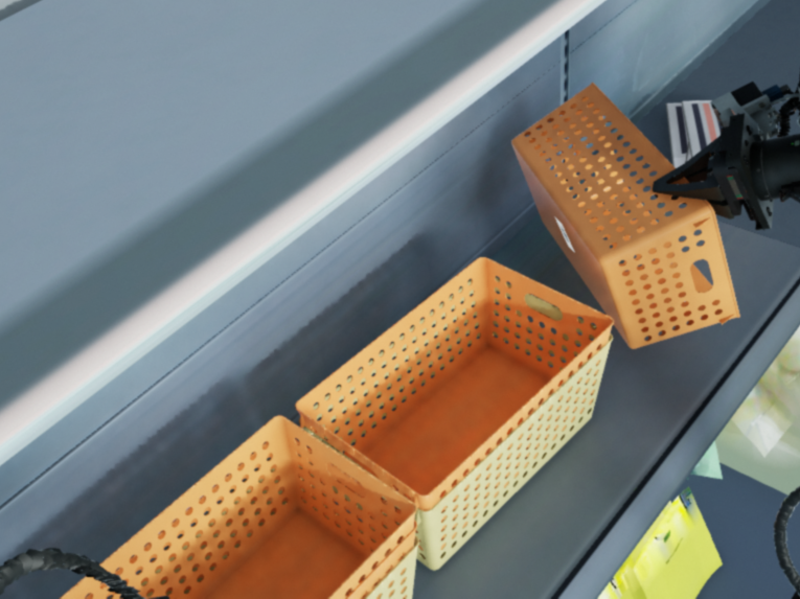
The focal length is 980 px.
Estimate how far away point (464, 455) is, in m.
1.00
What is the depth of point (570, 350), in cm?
101.7
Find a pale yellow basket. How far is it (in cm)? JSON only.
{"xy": [431, 521], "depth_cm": 85.4}
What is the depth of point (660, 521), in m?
1.45
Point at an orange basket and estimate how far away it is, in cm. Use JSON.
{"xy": [598, 270], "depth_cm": 100.1}
